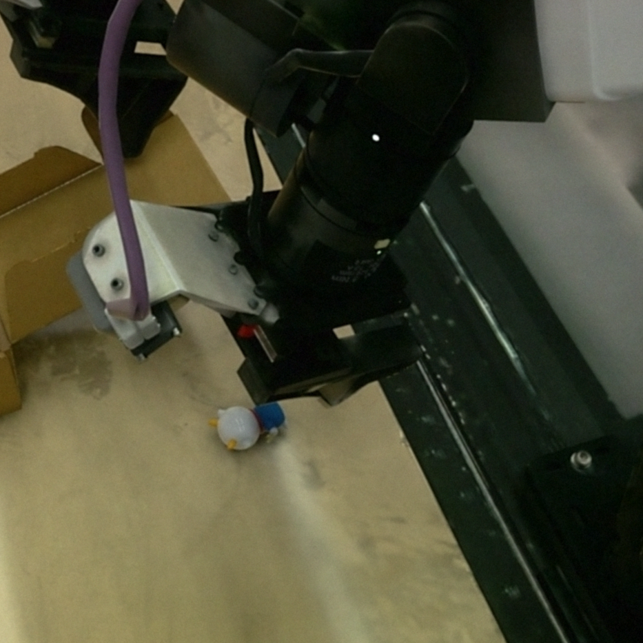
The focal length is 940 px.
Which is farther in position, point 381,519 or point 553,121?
point 553,121

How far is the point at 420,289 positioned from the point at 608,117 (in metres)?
0.280

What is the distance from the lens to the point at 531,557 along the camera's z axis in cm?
58.4

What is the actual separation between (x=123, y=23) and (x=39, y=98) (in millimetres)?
550

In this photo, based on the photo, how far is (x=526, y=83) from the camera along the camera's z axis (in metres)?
0.312

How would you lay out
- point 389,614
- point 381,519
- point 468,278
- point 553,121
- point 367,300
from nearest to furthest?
point 367,300 → point 389,614 → point 381,519 → point 468,278 → point 553,121

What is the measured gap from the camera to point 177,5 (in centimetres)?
89.7

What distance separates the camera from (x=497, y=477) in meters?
0.615

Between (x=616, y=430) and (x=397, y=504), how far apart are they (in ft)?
0.539

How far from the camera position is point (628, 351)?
2.248ft

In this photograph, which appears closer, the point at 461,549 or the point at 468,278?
the point at 461,549

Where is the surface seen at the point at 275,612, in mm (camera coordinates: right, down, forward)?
(-27, 171, 548)

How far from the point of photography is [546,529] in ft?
1.926

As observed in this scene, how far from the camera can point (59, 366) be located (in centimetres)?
63.7

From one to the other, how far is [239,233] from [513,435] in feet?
0.924

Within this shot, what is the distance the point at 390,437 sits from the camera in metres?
0.629

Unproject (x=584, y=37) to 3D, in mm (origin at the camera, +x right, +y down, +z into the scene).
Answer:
(82, -88, 293)

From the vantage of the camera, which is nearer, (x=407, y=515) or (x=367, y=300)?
(x=367, y=300)

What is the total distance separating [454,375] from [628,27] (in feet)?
1.293

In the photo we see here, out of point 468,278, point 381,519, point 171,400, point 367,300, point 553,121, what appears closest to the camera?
point 367,300

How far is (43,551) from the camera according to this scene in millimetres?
557

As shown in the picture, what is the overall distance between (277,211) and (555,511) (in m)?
0.273

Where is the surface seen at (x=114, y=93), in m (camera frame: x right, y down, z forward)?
(-0.066, -0.073, 0.300)
